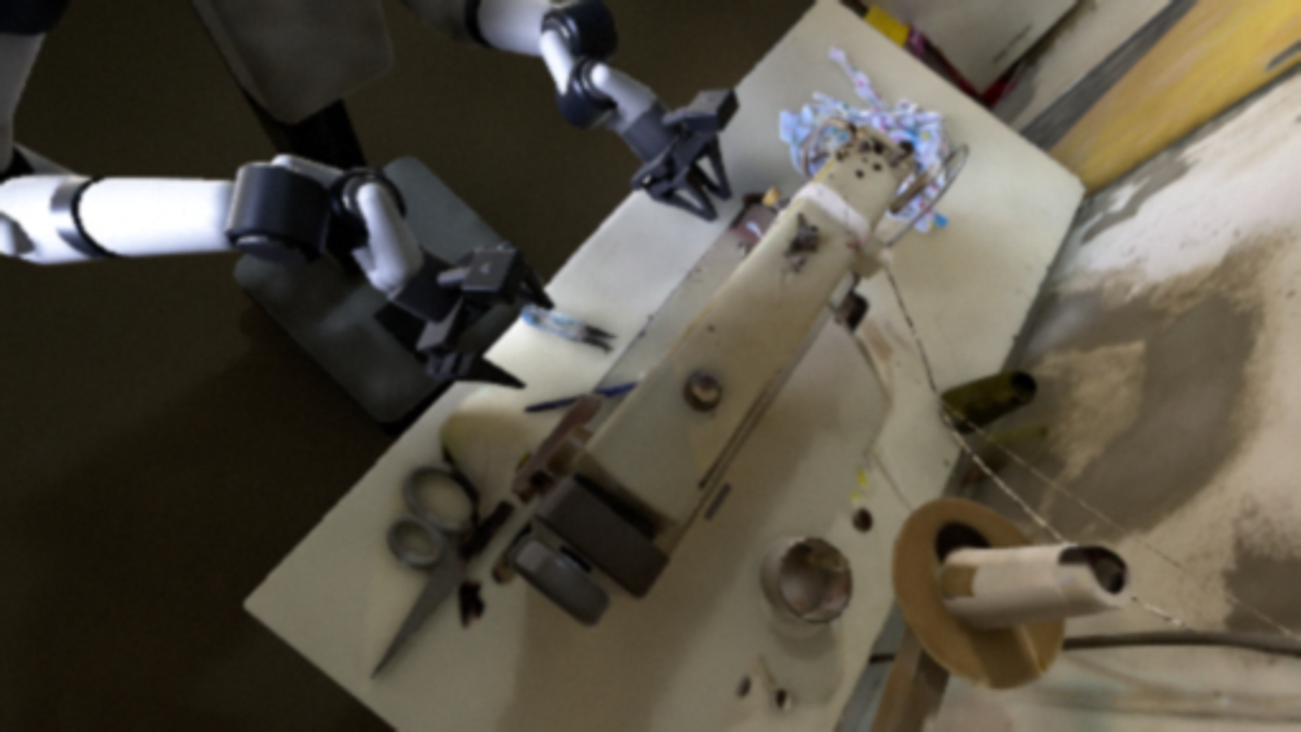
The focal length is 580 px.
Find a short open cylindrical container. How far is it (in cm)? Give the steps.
Pixel: (819, 598)
Edge pixels: (760, 579), (853, 579)
Size in pixels = 853 - 760 = 93 px
True size: about 9.4 cm
Distance = focal length * true size / size in pixels = 580 * 9.4 / 93 = 58.6 cm
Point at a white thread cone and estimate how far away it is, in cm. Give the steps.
Pixel: (1050, 573)
Edge pixels: (1033, 546), (1037, 622)
Size in pixels = sqrt((1037 - 1033)^2 + (622 - 546)^2) = 76 px
True size: about 4.3 cm
Distance = focal length * true size / size in pixels = 580 * 4.3 / 76 = 32.8 cm
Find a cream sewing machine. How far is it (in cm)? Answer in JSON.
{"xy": [677, 418], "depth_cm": 42.2}
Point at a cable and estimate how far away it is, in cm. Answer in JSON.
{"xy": [1266, 641], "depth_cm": 32.4}
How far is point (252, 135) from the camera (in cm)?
149.4
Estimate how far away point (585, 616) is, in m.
0.378
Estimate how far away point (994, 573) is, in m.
0.354
